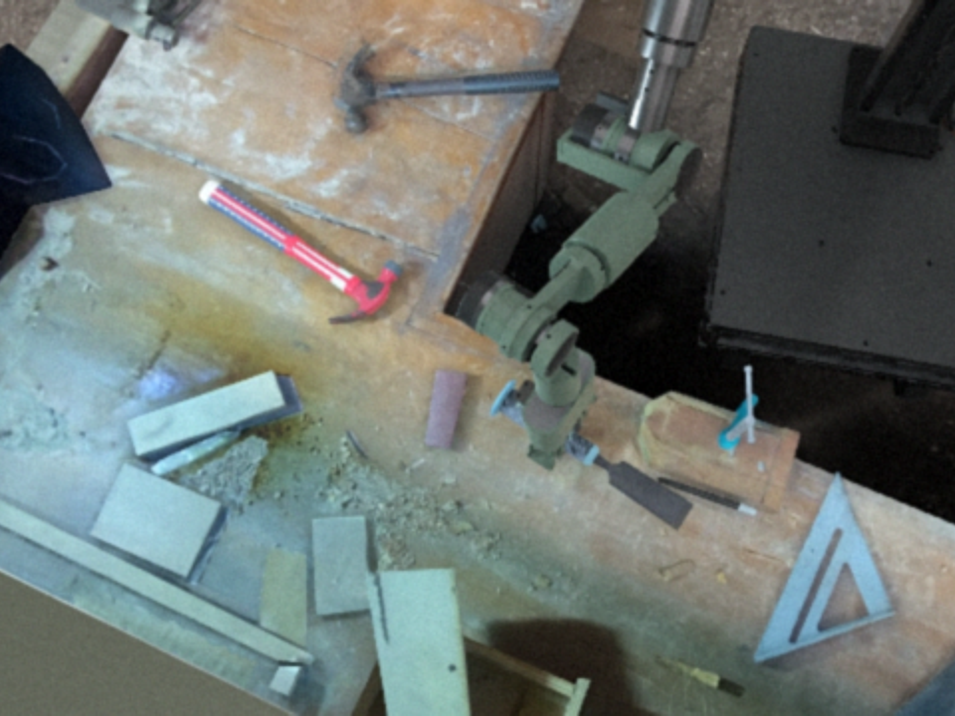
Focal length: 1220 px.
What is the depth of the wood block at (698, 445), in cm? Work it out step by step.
Physical size ~ 19.4 cm
Opposite edges: (638, 426), (789, 475)
Apparent size = sqrt((789 - 638)**2 + (475 - 426)**2) = 159 px
Depth = focal length * physical size / apparent size = 1220 * 19.4 / 159 = 148.9 cm
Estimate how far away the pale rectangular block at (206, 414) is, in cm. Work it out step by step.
Physical size ~ 18.7 cm
Opposite edges: (133, 439), (280, 389)
Apparent size = sqrt((280 - 133)**2 + (439 - 389)**2) = 155 px
Depth = focal length * physical size / apparent size = 1220 * 18.7 / 155 = 147.2 cm
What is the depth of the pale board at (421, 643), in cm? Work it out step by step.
Physical size ~ 9.6 cm
Opposite edges: (377, 648), (463, 639)
Apparent size = sqrt((463 - 377)**2 + (648 - 639)**2) = 86 px
Depth = focal length * physical size / apparent size = 1220 * 9.6 / 86 = 136.2 cm
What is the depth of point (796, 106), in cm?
216.5
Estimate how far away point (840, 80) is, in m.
2.18
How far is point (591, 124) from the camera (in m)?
1.34
